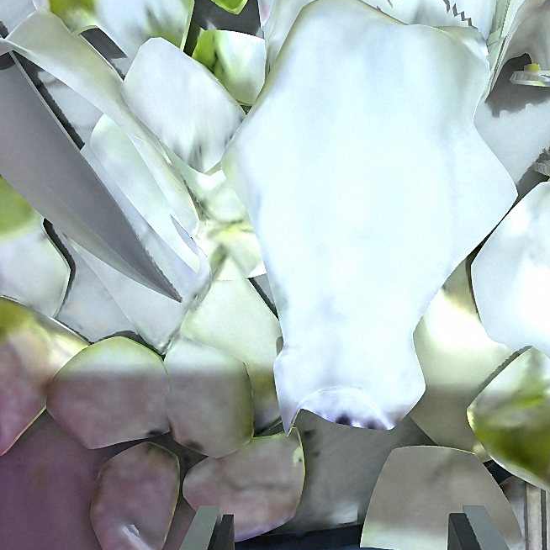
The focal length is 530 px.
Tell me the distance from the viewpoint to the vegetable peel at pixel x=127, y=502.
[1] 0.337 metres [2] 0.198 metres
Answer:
[2]
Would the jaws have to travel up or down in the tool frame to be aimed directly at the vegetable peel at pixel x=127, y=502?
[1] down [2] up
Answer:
[1]
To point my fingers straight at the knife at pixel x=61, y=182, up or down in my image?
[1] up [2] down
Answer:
[1]
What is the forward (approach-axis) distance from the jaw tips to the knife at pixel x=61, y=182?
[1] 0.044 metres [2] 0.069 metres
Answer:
[2]
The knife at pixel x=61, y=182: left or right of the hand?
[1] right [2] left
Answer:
[2]
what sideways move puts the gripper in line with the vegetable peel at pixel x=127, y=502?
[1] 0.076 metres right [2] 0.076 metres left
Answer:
[2]
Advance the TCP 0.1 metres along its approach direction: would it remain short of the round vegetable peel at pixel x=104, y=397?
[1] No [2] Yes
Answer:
[1]
